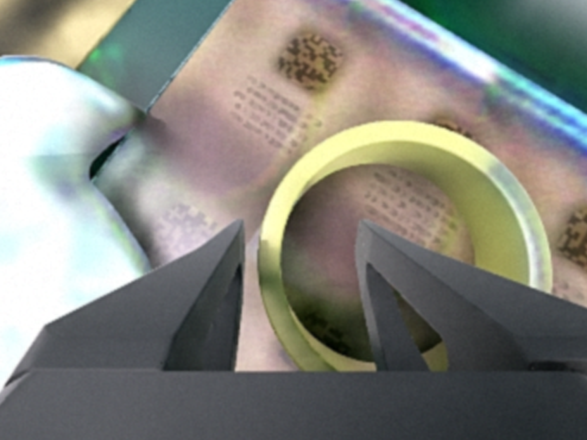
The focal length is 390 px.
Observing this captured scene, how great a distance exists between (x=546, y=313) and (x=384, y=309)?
54 millimetres

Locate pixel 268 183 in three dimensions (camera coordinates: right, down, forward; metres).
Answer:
(-0.011, -0.015, 0.154)

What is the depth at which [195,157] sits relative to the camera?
15.3cm

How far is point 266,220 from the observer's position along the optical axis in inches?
4.74

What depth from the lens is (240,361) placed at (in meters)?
0.148

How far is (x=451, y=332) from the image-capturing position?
6.8cm

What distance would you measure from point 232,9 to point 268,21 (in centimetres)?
1.7

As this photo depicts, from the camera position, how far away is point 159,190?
0.496ft

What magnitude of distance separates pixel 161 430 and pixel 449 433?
0.030 metres

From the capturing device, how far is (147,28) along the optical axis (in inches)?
6.17

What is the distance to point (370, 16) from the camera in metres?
0.162

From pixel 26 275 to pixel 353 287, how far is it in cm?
11.2

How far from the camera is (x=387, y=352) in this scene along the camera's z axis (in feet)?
0.340

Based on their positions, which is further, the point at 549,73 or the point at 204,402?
the point at 549,73

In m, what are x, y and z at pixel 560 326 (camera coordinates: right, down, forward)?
(0.035, 0.014, 0.055)

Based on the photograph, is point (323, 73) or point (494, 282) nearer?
point (494, 282)

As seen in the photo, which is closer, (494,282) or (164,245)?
(494,282)
